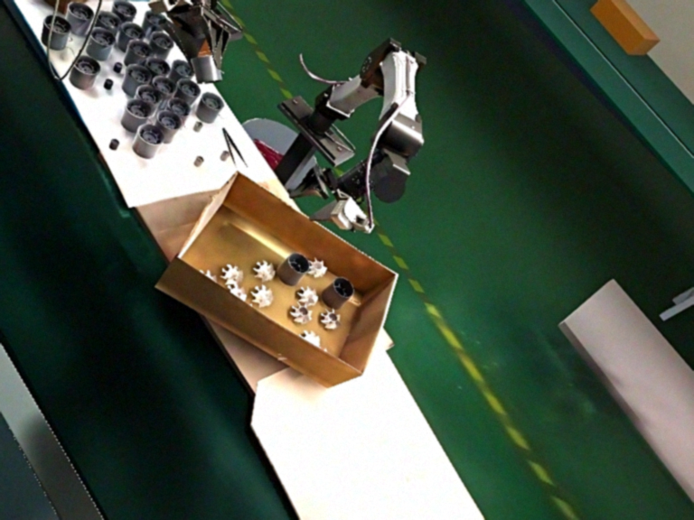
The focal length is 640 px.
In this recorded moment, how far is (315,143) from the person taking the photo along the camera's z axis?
66.34 inches

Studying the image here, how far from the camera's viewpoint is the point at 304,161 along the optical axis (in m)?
1.787

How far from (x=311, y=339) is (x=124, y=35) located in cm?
83.8

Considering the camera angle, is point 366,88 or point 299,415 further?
point 366,88

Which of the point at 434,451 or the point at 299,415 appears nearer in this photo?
the point at 299,415

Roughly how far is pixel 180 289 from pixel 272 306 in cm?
20.9

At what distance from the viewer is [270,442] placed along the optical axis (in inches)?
45.24

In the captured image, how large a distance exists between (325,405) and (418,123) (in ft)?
1.895

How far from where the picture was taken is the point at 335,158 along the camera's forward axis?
1679 millimetres

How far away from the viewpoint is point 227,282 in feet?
4.229

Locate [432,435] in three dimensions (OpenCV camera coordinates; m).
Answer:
(0.183, 0.376, 1.362)

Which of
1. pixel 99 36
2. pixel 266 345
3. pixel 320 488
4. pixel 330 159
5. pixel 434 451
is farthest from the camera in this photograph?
pixel 330 159

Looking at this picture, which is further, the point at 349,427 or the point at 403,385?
the point at 403,385

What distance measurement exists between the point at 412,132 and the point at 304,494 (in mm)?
684

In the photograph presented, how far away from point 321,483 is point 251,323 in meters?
0.318

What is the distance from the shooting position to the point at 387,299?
1.364m

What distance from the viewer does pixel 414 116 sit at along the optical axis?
1207 millimetres

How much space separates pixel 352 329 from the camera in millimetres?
1386

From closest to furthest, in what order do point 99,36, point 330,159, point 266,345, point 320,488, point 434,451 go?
point 320,488 < point 266,345 < point 434,451 < point 99,36 < point 330,159

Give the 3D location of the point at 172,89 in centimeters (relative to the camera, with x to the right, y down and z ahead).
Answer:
(-40.4, -39.4, 147.3)

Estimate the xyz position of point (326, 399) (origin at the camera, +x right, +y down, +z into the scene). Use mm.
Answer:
(-40, 278, 1267)

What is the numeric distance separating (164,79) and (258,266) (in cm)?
50.1

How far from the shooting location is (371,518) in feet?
3.849
